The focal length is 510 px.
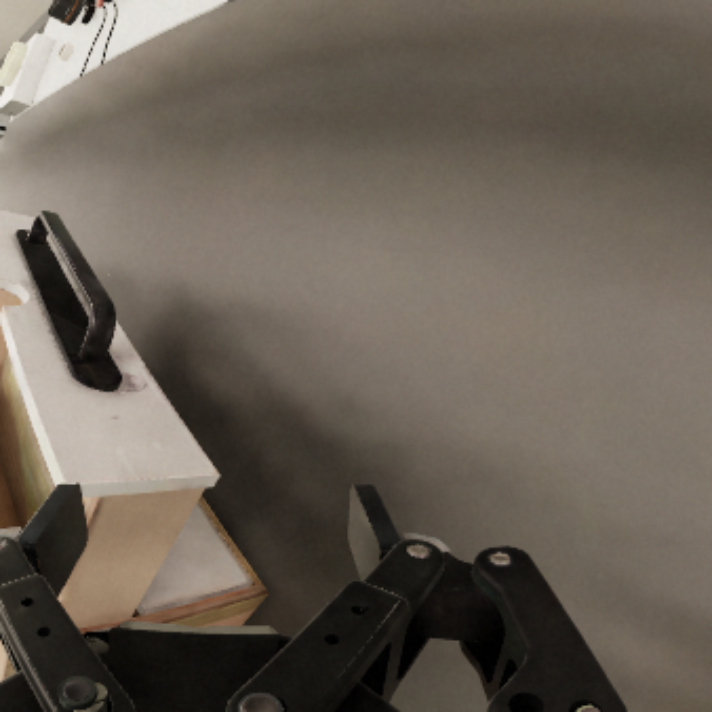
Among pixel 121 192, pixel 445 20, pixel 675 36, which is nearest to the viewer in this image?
pixel 675 36

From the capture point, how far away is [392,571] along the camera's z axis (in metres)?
0.098

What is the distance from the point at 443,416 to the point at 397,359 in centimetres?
4.7

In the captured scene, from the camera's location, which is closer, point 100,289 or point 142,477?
point 142,477

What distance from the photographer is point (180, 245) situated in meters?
0.460

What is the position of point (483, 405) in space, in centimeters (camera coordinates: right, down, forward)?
(7.2, 2.7, 27.9)

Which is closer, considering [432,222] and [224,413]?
[432,222]

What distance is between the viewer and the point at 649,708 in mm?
194

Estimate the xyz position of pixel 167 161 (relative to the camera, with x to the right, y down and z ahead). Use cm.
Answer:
(-19.9, -21.6, 49.6)

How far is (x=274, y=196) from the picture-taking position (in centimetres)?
39.2

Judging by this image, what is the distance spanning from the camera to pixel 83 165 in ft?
2.101

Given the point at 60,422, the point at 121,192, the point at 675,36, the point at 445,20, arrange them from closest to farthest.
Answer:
the point at 60,422 → the point at 675,36 → the point at 445,20 → the point at 121,192

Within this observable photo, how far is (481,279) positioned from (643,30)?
19.7 centimetres

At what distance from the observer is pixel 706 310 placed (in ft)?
0.703

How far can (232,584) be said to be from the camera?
334 mm

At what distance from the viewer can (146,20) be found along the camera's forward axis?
61.4 centimetres

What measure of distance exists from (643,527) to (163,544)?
249 millimetres

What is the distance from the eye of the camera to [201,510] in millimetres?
385

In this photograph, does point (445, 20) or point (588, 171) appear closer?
point (588, 171)

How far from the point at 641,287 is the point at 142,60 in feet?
2.217

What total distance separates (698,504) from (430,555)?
0.613 feet

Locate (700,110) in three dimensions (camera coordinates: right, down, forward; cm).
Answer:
(19.8, -13.6, 21.6)

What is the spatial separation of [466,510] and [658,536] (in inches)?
4.34
